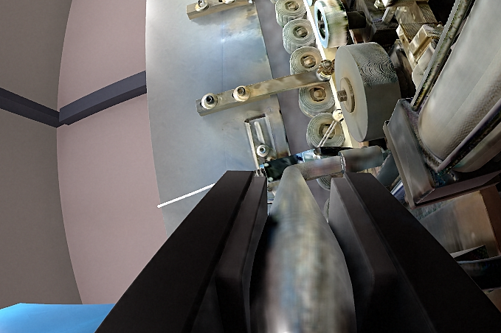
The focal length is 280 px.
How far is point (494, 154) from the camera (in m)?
0.101
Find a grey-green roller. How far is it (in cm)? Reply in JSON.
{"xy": [311, 101], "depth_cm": 42.4}
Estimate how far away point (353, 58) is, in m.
0.278
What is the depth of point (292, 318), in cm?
2.1
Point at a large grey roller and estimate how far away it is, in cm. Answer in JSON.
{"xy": [364, 92], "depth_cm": 27.3}
